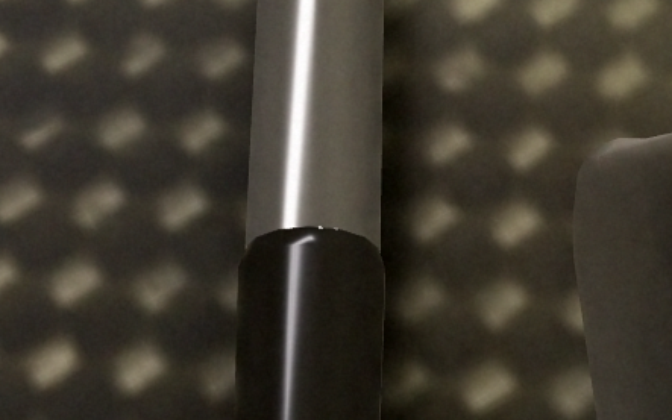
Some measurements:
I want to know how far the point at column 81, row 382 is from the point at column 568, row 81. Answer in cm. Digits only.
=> 4.2
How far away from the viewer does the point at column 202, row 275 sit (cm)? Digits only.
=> 12.5
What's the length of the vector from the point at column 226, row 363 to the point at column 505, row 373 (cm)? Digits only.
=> 1.9
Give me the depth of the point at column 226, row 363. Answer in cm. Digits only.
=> 12.2
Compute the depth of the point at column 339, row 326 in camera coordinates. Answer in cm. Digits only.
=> 11.3
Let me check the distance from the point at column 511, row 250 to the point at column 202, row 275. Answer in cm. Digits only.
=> 2.2
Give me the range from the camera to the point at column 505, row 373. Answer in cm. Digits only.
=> 12.1
